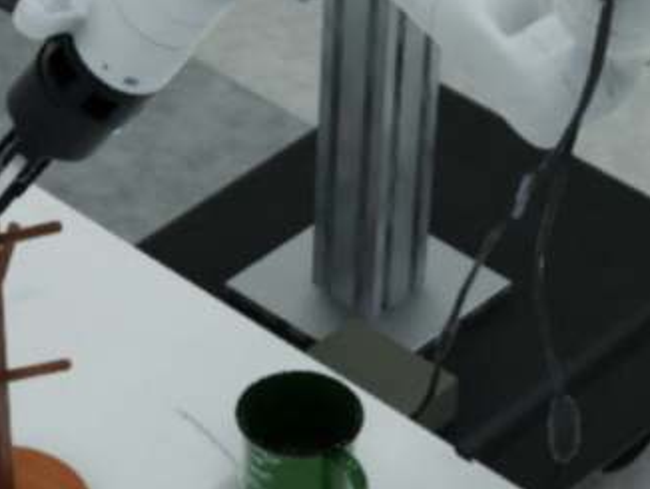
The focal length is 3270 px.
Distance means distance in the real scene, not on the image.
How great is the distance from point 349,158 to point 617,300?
330 mm

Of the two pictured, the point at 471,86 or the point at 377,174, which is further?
the point at 471,86

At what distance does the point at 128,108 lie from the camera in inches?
84.28

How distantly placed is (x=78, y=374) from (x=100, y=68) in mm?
543

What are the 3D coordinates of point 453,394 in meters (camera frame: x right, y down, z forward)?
(0.119, 0.139, 3.050)

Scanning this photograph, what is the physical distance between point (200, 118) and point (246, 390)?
4.456 feet

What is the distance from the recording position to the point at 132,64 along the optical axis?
210.2 centimetres

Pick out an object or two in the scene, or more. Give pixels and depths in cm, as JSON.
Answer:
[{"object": "green mug", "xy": [314, 418], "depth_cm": 252.7}]

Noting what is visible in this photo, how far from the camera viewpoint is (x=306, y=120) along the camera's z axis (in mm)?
3828

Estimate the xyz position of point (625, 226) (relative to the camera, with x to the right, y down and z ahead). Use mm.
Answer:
(302, -18, 3309)

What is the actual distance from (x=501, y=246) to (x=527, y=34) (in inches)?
29.42

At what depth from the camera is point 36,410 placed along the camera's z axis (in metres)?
2.57

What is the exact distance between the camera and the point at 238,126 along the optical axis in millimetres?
3807

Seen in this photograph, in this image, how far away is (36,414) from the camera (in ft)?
8.42

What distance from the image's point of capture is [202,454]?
2.54m

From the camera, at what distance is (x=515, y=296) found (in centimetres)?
321.7
